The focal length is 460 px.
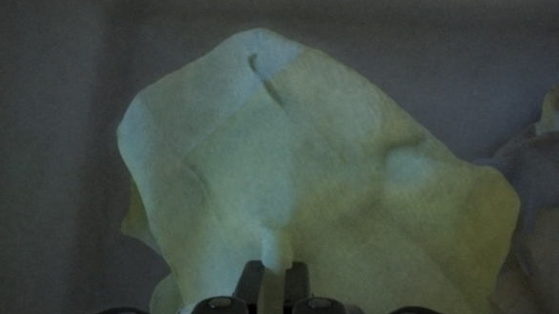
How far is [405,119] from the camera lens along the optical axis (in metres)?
0.17

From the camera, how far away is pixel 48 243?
0.25 meters

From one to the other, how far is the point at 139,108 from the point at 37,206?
0.278 feet

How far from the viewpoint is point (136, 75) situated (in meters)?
0.30

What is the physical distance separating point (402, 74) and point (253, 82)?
15.0 cm

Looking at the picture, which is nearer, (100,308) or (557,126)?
(557,126)

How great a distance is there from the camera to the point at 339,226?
0.16 metres

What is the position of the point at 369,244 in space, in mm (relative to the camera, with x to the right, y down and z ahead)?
(33, 32, 165)

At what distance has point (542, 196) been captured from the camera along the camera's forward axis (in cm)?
19.7

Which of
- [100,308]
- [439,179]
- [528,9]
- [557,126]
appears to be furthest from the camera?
[528,9]

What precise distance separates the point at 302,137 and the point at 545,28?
0.732ft

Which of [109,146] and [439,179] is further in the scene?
[109,146]

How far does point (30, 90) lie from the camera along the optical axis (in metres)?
0.23

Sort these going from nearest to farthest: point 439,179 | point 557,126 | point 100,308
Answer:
point 439,179 → point 557,126 → point 100,308

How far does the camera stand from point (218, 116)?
0.18 metres

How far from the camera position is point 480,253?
0.18 m

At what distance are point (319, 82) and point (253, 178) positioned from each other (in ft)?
0.15

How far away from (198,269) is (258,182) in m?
0.04

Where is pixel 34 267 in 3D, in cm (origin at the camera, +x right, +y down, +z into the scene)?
(-12.4, 5.6, 23.5)

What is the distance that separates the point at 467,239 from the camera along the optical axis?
0.586 ft

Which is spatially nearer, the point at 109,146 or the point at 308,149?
the point at 308,149

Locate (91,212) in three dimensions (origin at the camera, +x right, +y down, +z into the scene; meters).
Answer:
(-0.114, 0.034, 0.281)

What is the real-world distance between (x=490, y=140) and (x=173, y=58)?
0.689 feet
